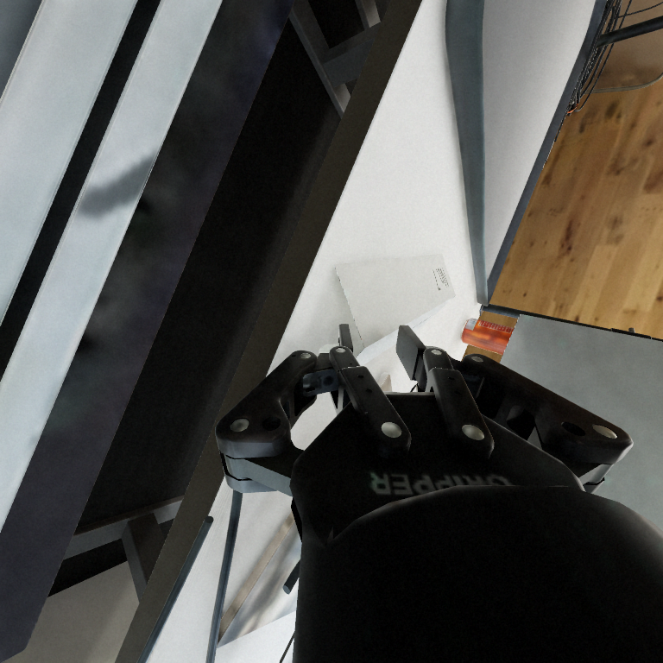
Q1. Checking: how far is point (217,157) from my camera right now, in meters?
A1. ~0.335 meters

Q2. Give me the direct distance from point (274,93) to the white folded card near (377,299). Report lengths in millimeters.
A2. ~1004 millimeters

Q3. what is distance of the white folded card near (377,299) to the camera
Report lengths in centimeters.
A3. ~17.3 centimeters

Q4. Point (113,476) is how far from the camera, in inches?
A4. ~30.1 inches

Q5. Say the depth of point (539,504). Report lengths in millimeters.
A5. ~34 millimeters

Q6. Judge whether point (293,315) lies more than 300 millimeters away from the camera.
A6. No

